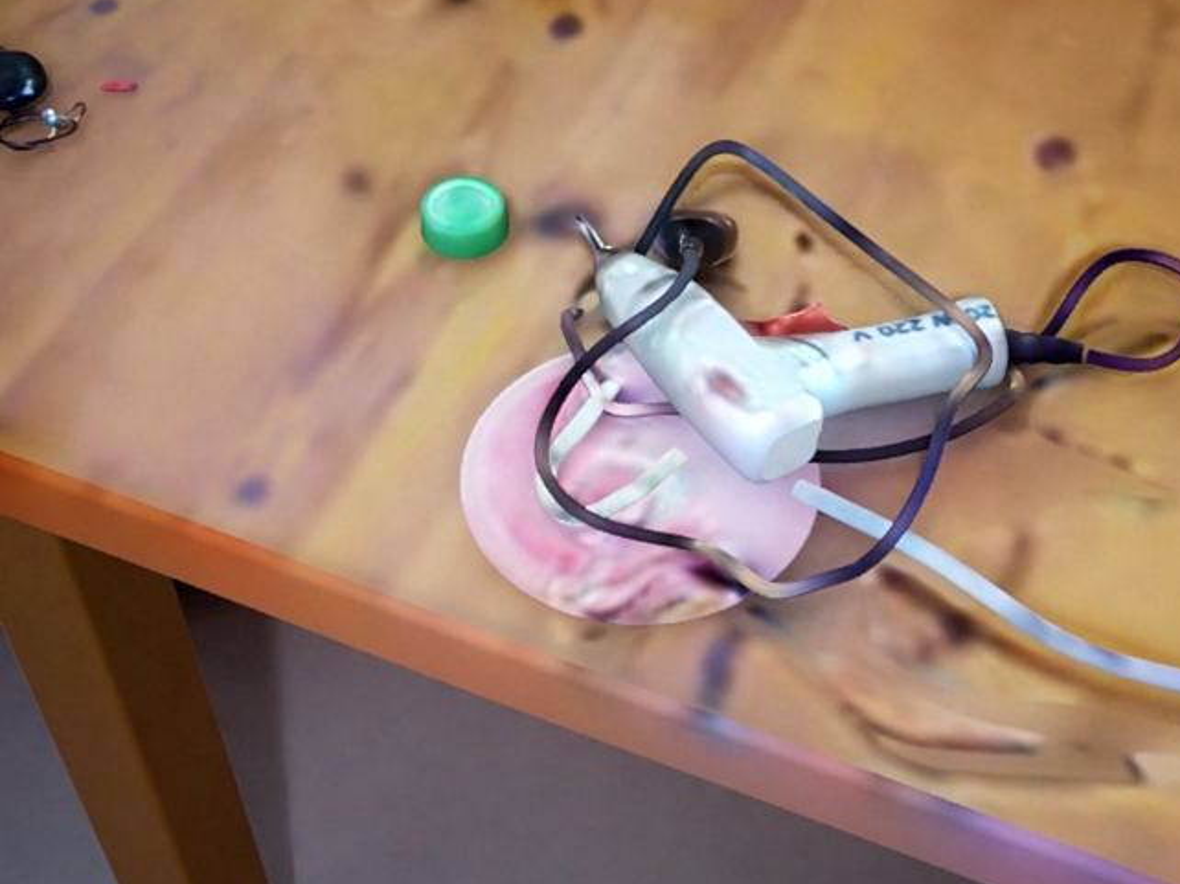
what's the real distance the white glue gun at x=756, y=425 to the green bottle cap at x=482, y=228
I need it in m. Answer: 0.138m
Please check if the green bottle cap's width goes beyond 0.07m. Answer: no
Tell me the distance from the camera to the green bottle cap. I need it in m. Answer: 0.689m
